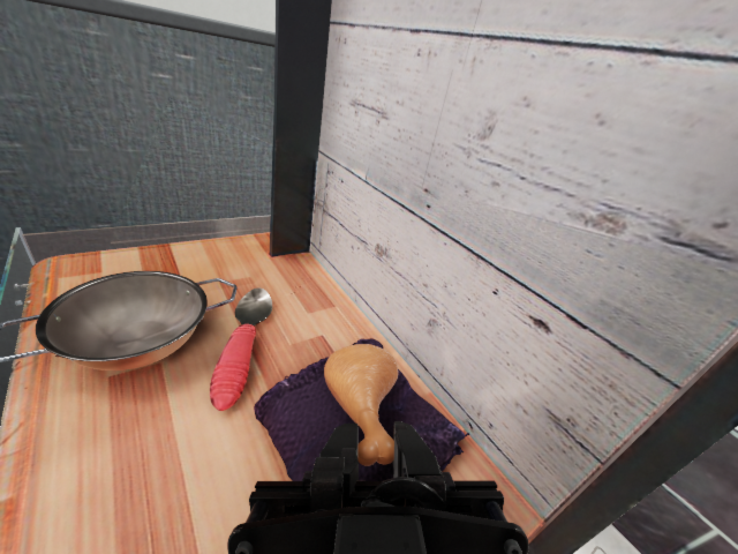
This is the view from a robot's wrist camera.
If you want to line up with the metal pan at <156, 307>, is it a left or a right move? Left.
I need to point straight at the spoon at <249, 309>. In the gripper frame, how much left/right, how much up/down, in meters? Left by 0.112 meters; up by 0.055 meters.
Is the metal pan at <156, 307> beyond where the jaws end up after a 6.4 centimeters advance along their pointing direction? Yes.
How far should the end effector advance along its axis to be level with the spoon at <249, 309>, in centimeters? 12.6 centimeters.
